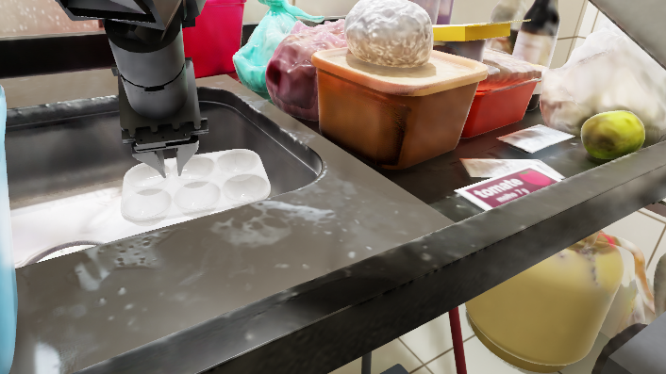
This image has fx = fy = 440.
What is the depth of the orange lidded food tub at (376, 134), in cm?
41.6
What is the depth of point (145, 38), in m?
0.325
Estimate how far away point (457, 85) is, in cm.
37.4
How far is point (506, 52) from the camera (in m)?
0.563
